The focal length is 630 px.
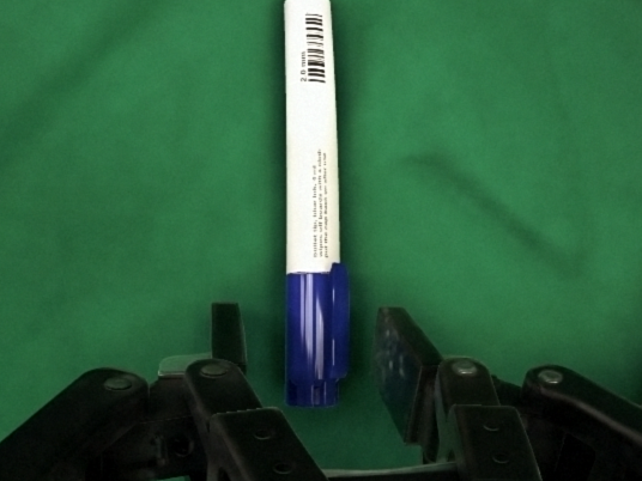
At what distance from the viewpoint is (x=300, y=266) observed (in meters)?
0.17

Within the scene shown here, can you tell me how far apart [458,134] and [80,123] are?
119 millimetres

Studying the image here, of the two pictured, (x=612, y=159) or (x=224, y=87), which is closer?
(x=224, y=87)

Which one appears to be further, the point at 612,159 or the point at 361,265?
the point at 612,159

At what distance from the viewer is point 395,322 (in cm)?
15.9

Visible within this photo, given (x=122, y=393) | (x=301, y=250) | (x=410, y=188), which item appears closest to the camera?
(x=122, y=393)

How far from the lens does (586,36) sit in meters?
0.22

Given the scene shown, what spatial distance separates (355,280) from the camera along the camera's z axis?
0.19 m

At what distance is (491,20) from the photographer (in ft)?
0.69

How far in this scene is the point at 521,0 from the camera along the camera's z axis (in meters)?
0.22

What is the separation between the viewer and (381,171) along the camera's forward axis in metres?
0.20

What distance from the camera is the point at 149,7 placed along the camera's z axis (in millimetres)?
190

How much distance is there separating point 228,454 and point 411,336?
7.1 cm

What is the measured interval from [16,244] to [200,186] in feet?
0.19

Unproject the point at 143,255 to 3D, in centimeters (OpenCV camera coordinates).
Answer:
(-5.2, 0.5, 17.9)

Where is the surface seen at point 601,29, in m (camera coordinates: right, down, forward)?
(0.114, -0.081, 0.227)

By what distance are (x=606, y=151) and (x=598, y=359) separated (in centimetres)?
7.4
